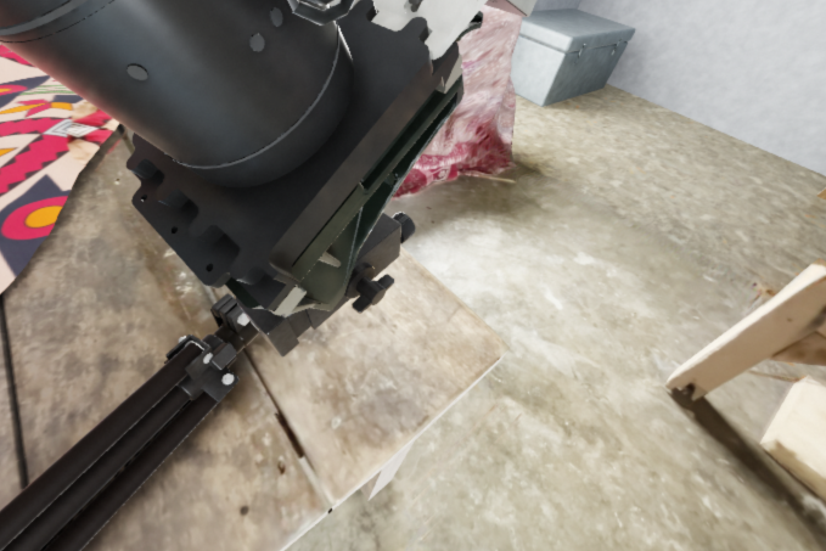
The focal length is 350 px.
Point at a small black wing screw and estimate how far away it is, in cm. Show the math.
Pixel: (369, 298)
Opposite edges: (352, 308), (387, 273)
Size in the image = sqrt((387 - 352)^2 + (308 - 273)^2) = 49 px
Real size: about 2.8 cm
Depth = focal length * real size / size in the image = 350 * 2.8 / 49 = 20.0 cm
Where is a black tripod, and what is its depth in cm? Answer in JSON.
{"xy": [140, 420], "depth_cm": 22.0}
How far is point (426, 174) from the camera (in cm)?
137.9
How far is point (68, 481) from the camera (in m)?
0.187
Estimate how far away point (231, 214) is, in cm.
9.1
